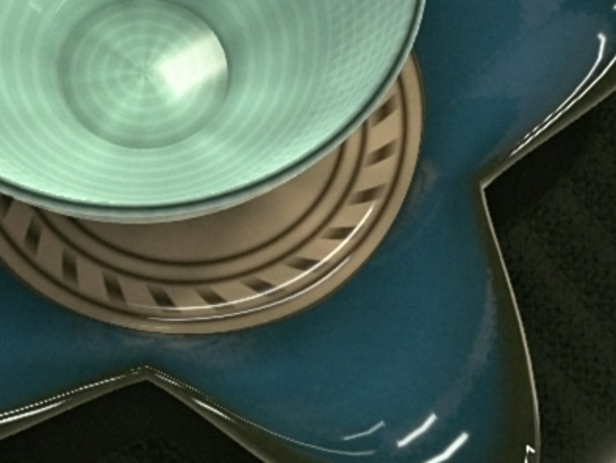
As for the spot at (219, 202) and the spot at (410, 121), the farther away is the spot at (410, 121).
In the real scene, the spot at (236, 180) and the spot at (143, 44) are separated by 54 millimeters, point to point.
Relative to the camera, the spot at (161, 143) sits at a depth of 270 millimeters.
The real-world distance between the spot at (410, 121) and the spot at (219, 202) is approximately 82 millimeters.
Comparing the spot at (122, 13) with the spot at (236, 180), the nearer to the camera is the spot at (236, 180).
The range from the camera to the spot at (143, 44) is 278 millimeters.
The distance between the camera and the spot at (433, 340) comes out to 239 millimeters.
